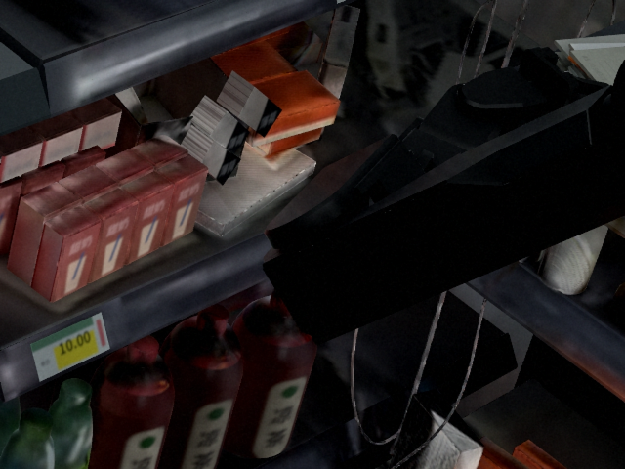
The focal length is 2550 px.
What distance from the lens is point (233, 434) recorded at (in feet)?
9.099

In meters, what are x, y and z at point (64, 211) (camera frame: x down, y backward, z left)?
(-0.021, -2.309, 0.225)

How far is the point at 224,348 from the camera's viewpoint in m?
2.652

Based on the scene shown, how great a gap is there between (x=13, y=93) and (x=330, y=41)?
2.237ft

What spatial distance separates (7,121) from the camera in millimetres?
2055

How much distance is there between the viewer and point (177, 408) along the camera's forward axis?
267.4cm

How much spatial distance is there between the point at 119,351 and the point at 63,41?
1.897 ft

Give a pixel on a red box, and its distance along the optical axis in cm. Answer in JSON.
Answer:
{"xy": [86, 247], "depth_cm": 232.0}

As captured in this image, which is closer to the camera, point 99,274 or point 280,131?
point 99,274

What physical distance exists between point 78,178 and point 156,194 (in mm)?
75

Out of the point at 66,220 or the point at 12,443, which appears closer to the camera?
the point at 66,220

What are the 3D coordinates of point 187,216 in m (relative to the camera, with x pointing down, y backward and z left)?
(-0.017, -2.437, 0.120)

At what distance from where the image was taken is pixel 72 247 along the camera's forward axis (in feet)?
7.547

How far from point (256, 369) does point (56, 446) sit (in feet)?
0.909

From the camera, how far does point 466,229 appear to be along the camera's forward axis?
192.6cm

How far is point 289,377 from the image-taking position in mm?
2725

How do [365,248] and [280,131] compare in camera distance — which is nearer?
[365,248]

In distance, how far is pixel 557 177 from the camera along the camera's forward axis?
1869 mm
